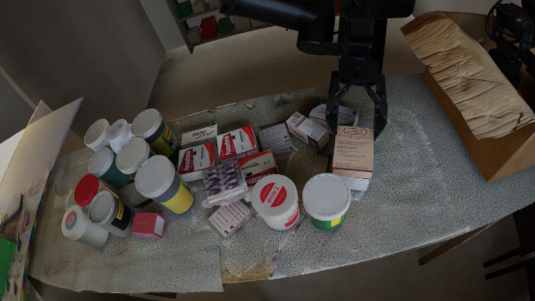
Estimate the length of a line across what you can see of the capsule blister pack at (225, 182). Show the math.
Physical size ~ 8.6 cm
Endpoints: (205, 191), (244, 176)
Size in the image = sqrt((244 - 205)**2 + (191 - 176)**2) = 42 px
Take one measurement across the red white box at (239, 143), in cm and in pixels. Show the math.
Physical size ~ 9.0 cm
Endpoints: (218, 150), (255, 138)
Size in the image = sqrt((255 - 218)**2 + (150 - 138)**2) = 39 px
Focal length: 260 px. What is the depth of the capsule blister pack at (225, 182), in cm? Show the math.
Distance from the camera = focal length * physical size / size in the image = 260 * 8.6 / 42 = 53.2 cm
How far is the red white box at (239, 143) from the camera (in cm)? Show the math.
Distance from the camera = focal length * physical size / size in the image = 260 * 9.0 / 39 = 60.0 cm
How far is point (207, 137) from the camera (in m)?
0.62
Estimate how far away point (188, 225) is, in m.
0.54
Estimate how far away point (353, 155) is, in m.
0.46
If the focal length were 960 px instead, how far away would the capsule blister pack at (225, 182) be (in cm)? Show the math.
Distance from the camera = focal length * physical size / size in the image = 960 * 8.6 / 42 = 196.6 cm
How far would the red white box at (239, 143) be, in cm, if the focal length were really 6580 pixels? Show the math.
Distance from the camera = focal length * physical size / size in the image = 6580 * 9.0 / 39 = 1518.5 cm
